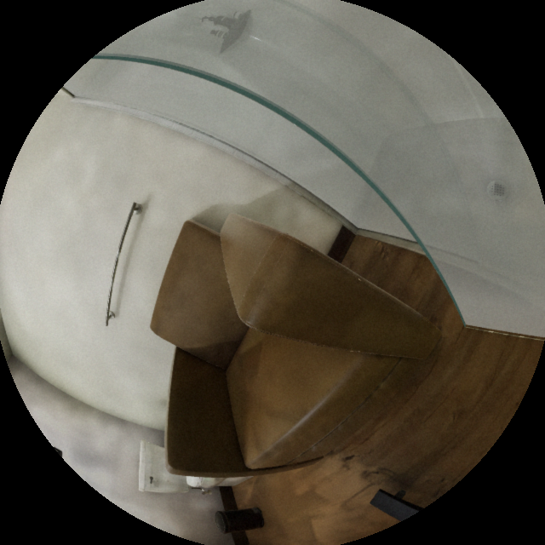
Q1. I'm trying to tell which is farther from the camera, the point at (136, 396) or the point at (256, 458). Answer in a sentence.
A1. The point at (136, 396) is the more distant one.

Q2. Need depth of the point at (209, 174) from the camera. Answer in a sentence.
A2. Its depth is about 772 millimetres.

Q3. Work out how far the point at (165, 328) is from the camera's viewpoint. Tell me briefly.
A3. About 767 millimetres from the camera.

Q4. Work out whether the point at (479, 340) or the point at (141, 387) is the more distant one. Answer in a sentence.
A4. The point at (141, 387), it's more distant.

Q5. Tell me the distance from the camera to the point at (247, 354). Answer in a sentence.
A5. I'd say 654 millimetres.

